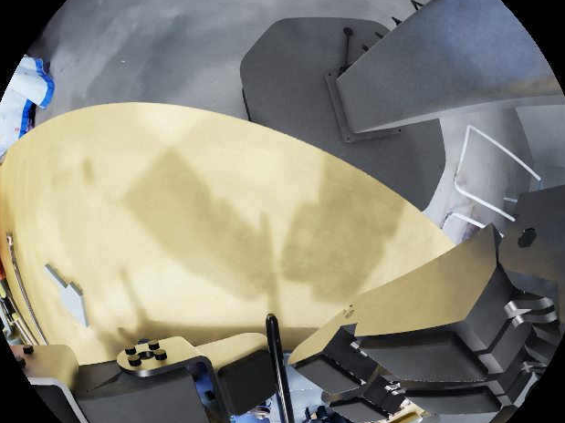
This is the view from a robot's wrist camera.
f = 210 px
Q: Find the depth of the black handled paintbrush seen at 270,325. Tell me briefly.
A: 6.2 centimeters.
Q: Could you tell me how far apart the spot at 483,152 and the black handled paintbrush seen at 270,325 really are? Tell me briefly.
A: 188.3 centimeters or so.
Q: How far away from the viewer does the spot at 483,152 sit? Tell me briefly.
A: Depth: 103.5 centimeters.
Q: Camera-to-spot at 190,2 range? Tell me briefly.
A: Looks like 61.6 centimeters.
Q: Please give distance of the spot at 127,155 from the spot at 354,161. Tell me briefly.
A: Around 47.5 centimeters, point to point.
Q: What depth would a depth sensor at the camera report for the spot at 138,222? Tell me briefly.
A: Close to 7.7 centimeters.
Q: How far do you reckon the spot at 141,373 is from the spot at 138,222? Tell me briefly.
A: Close to 6.3 centimeters.
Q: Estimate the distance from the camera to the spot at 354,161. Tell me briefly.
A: 47.1 centimeters, roughly.
